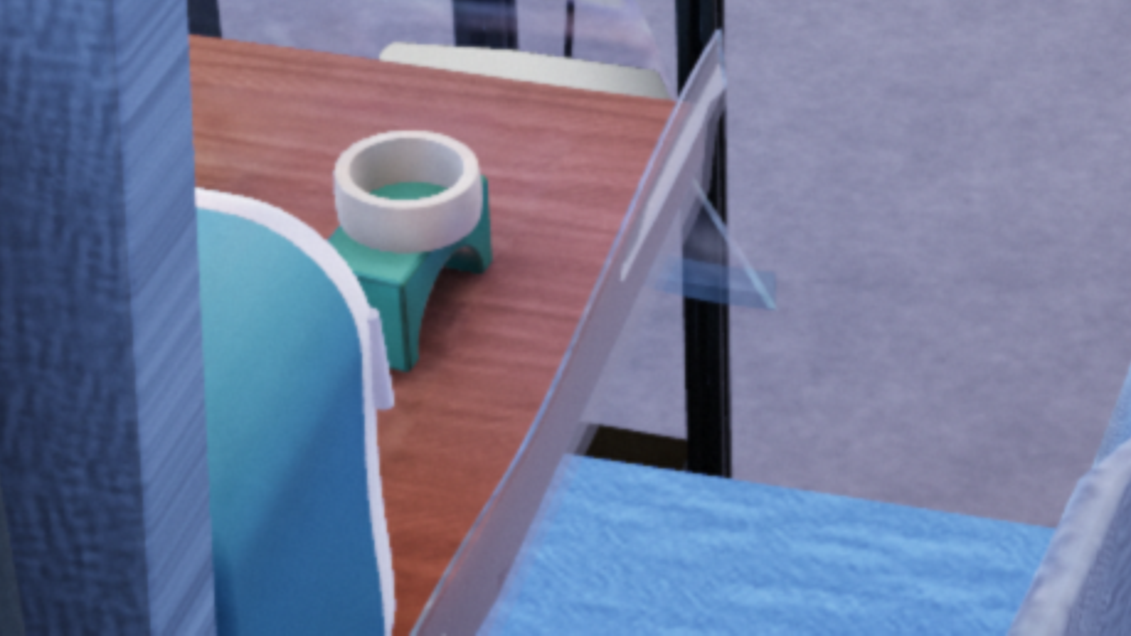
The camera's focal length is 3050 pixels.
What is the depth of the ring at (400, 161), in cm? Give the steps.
Actual span ≈ 4.1 cm
Opposite edges: (335, 192), (482, 192)
Span in the image = 482 - 335 = 147 px
Distance = focal length · actual span / span in the image = 3050 · 4.1 / 147 = 85.1 cm
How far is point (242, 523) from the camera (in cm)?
61.4
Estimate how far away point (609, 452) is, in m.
1.661
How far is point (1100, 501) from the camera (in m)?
0.632
